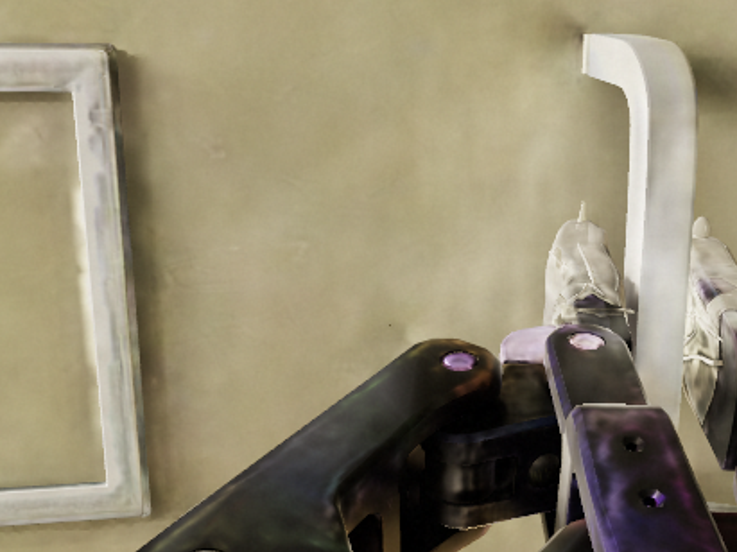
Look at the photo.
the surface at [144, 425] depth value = 18 centimeters
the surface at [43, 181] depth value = 17 centimeters
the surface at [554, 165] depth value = 17 centimeters
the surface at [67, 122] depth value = 16 centimeters
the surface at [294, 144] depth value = 17 centimeters
